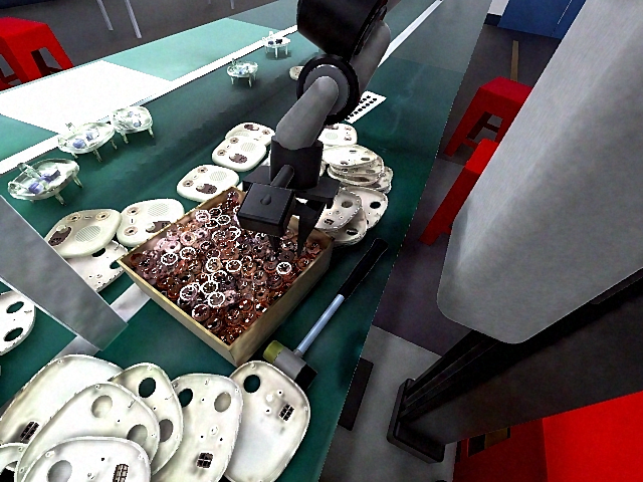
Find the depth of the surface at (x=473, y=239).
Answer:
10.1 inches
Next: the surface at (x=443, y=352) or the surface at (x=91, y=353), which is closer to the camera?
Answer:
the surface at (x=91, y=353)
Checking: how far is the hammer at (x=296, y=368) from my camera right now?
Answer:
13.4 inches
Tell me how far into the scene the surface at (x=182, y=326) sits, measured from the camera.
Answer:
15.3 inches
the depth at the surface at (x=205, y=397)?
Answer:
12.8 inches
Estimate, in the real 3D scene, the distance from the hammer at (x=296, y=368) to the surface at (x=443, y=352).
Answer:
39.8 inches
Work out how far the surface at (x=349, y=307) is from the surface at (x=473, y=239).
Answer:
8.5 inches
